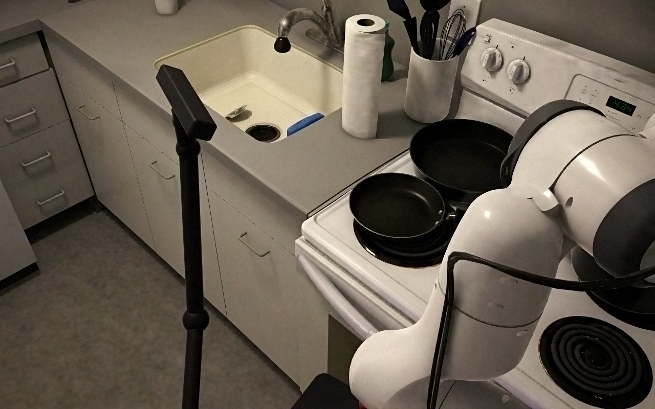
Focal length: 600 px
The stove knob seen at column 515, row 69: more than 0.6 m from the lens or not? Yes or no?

yes

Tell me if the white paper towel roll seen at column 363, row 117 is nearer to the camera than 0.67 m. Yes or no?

no

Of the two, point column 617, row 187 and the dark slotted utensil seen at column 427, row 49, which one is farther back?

the dark slotted utensil seen at column 427, row 49

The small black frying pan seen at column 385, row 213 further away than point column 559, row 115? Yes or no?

yes

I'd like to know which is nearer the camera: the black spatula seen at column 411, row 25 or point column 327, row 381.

point column 327, row 381

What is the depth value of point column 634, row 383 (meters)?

1.02 m

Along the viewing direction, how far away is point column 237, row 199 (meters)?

1.59 m

